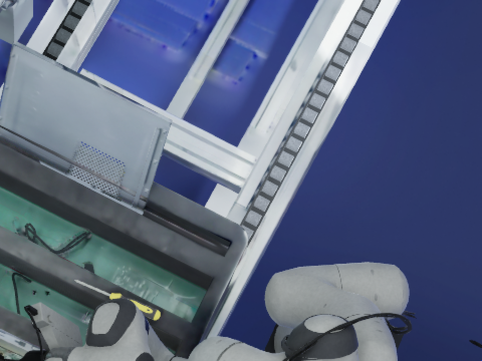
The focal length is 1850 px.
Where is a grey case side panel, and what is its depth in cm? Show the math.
Position in the image: (88, 108)
Edge pixels: (3, 89), (157, 167)
Apparent size = √((157 - 3)² + (167 - 89)²) = 173 px
True size ≈ 33.2 cm
Depth = focal length · true size / apparent size = 1850 · 33.2 / 173 = 355.0 cm
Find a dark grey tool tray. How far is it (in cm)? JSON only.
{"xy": [165, 240], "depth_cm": 354.2}
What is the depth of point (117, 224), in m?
3.547
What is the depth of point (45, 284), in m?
3.590
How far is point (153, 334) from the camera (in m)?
3.184
